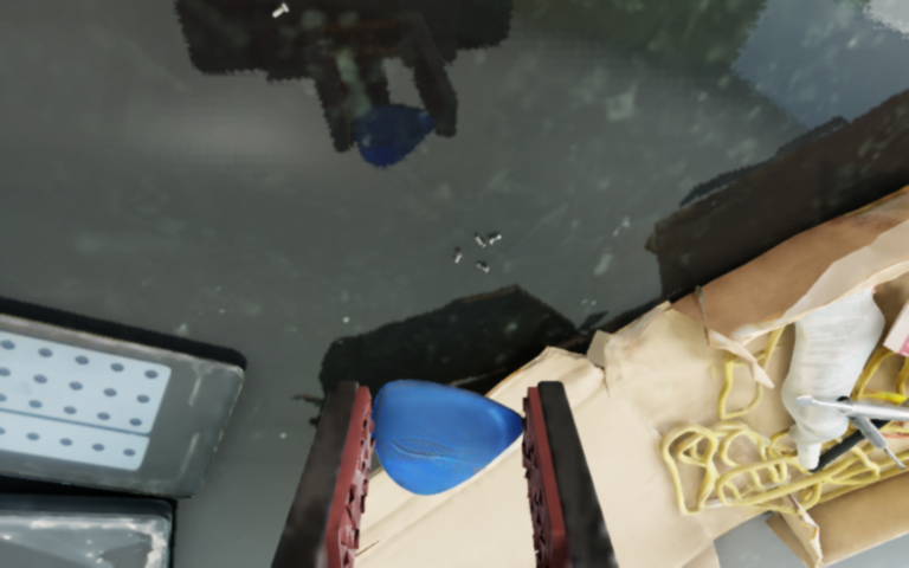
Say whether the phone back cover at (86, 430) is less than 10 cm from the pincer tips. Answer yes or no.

No

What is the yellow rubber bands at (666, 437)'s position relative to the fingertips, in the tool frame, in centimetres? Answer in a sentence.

Relative to the gripper's fingertips, the yellow rubber bands at (666, 437) are positioned 8.5 cm to the right, 8.3 cm down and 9.4 cm forward.

